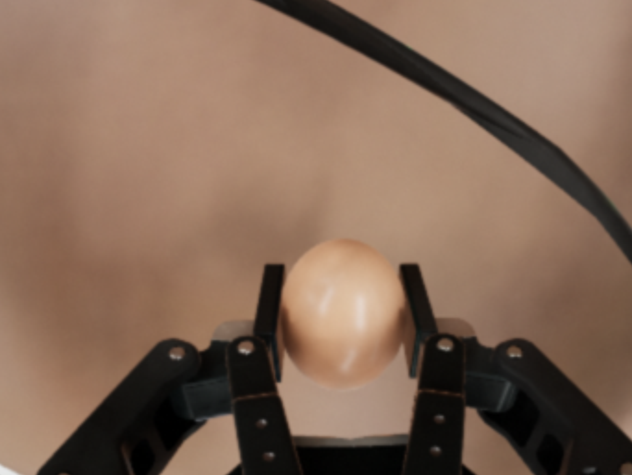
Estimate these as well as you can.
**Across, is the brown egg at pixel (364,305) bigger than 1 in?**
Yep.

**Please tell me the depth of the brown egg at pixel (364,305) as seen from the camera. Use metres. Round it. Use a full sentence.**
The brown egg at pixel (364,305) has a depth from the camera of 0.13 m.

